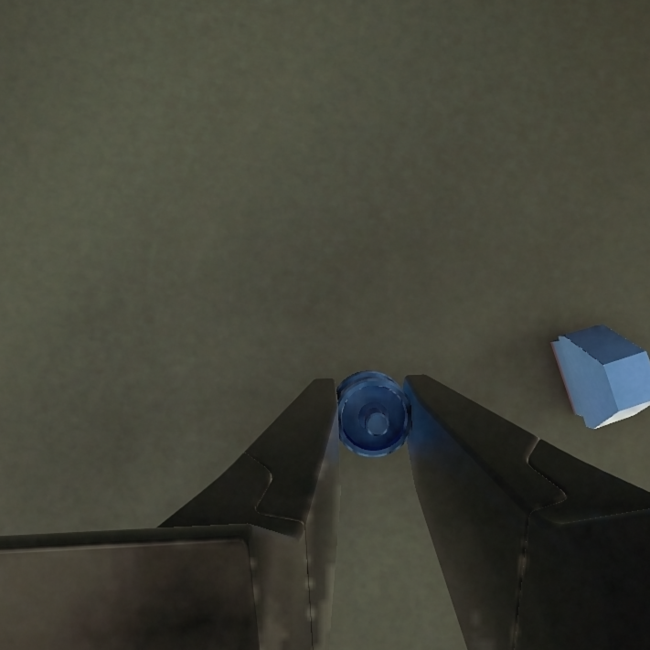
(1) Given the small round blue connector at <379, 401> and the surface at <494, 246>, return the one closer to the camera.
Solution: the small round blue connector at <379, 401>
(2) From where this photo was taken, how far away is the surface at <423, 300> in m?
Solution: 0.141 m
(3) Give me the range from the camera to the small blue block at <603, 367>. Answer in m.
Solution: 0.115 m
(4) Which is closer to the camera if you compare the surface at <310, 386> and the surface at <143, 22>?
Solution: the surface at <310, 386>
